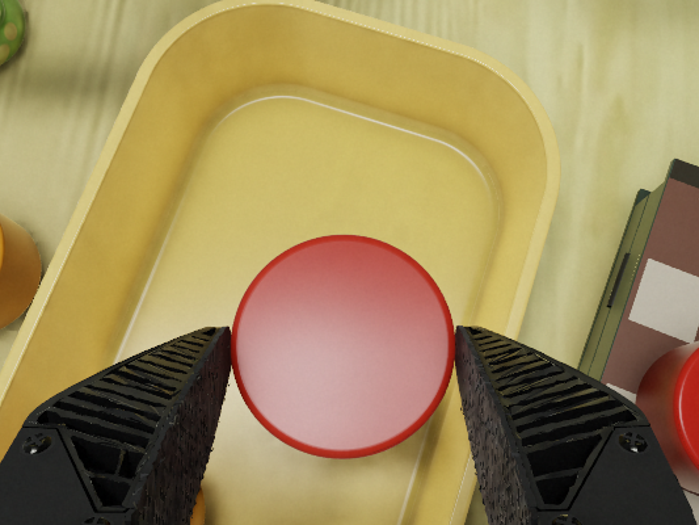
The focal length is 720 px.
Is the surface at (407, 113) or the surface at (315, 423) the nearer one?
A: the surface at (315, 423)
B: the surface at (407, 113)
A: the surface at (315, 423)

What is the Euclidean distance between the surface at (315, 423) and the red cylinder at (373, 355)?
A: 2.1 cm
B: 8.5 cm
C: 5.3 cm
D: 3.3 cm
A: 2.1 cm

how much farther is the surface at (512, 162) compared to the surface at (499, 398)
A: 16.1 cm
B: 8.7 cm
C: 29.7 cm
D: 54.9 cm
A: 16.1 cm

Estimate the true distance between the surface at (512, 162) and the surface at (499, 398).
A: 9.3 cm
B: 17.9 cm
B: 17.9 cm

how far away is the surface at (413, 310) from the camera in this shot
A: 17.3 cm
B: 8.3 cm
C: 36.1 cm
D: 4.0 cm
A: 17.3 cm

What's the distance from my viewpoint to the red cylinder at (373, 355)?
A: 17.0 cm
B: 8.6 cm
A: 17.0 cm

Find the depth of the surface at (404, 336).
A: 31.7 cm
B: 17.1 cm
B: 17.1 cm

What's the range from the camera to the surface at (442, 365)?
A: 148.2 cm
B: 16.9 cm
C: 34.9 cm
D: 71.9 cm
B: 16.9 cm

